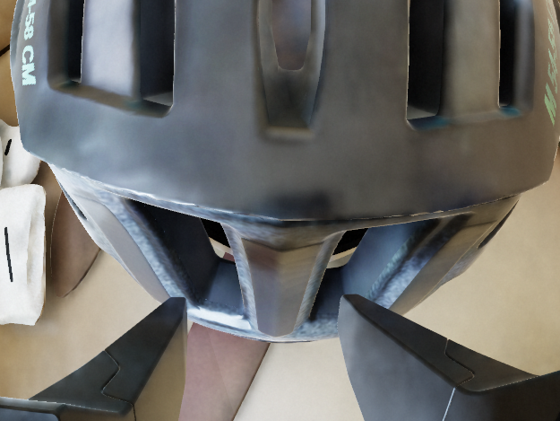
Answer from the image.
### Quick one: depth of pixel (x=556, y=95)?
Roughly 11.2 cm.

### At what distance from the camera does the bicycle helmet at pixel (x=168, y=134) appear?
I'd say 9.0 cm.

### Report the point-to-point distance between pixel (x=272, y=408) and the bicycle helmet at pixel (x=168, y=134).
Roughly 17.0 cm.

